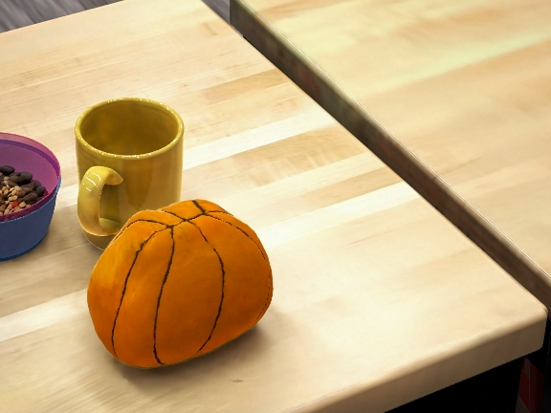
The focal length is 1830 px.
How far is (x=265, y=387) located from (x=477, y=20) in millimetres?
586

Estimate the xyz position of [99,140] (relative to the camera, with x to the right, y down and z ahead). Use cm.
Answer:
(-14.4, -5.5, 150.6)

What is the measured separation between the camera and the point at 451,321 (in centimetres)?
144.2

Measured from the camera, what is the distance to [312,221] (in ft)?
5.058

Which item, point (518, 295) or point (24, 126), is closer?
point (518, 295)

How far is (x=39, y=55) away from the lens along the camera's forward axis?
5.703ft

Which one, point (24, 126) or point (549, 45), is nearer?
point (24, 126)

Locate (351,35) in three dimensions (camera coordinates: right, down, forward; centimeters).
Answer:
(7.4, -16.6, 178.7)

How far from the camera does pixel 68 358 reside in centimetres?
139.1

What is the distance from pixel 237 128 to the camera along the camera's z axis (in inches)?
64.98

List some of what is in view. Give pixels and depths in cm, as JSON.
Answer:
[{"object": "orange plush basketball", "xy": [167, 282], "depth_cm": 132.0}]

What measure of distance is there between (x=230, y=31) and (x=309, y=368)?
1.636ft

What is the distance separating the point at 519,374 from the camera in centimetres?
149.8

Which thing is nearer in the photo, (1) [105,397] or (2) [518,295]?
(1) [105,397]

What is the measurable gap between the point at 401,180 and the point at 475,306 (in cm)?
17.8

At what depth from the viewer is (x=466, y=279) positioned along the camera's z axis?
1.485m

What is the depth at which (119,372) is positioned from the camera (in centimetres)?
138.0

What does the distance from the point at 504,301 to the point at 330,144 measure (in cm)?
25.3
